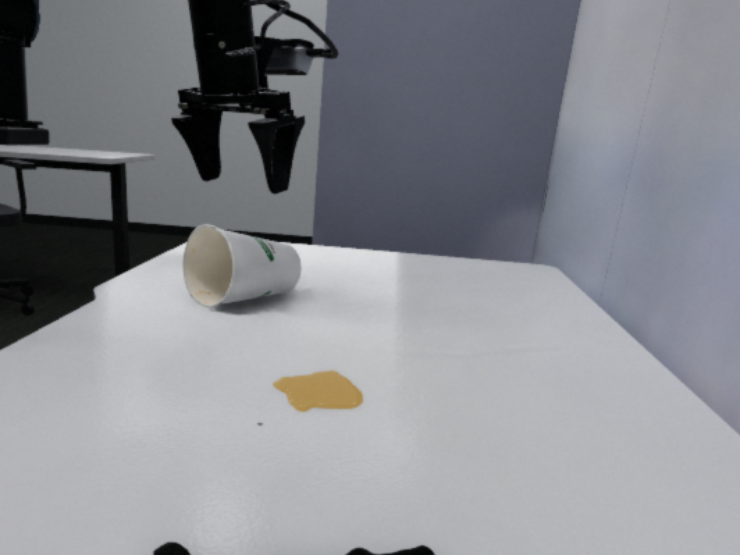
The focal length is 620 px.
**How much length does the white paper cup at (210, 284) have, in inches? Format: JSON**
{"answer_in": 5.2}

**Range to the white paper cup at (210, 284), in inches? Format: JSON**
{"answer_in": 28.0}

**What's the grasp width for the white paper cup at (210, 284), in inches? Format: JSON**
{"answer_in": 2.9}

